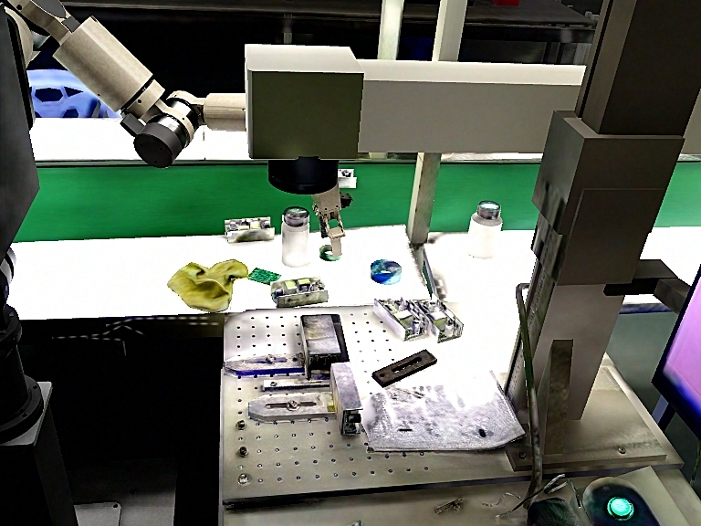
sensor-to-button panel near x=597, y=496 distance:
86.0 centimetres
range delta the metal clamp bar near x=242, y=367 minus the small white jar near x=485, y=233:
-35.0 centimetres
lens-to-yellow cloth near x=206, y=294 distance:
125.6 centimetres
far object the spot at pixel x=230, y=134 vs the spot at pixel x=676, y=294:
the spot at pixel x=230, y=134
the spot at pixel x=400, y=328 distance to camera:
115.3 centimetres
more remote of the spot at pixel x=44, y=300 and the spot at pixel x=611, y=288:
the spot at pixel x=44, y=300
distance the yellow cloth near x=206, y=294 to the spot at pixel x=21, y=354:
124.4 centimetres
